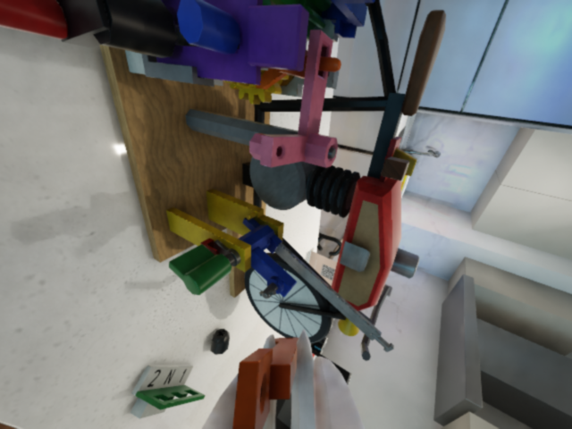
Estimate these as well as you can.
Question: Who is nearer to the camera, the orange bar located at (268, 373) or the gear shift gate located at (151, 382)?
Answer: Going with the orange bar.

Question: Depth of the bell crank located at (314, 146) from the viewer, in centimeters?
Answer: Roughly 15.8 centimeters.

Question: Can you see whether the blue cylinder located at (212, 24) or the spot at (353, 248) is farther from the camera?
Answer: That's the spot at (353, 248).

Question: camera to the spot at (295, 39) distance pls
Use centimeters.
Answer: Roughly 9.3 centimeters from the viewpoint.

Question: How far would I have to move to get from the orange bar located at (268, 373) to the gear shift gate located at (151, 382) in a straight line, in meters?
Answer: Roughly 0.345 meters in a straight line.

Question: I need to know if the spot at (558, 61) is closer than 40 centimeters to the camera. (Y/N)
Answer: N.

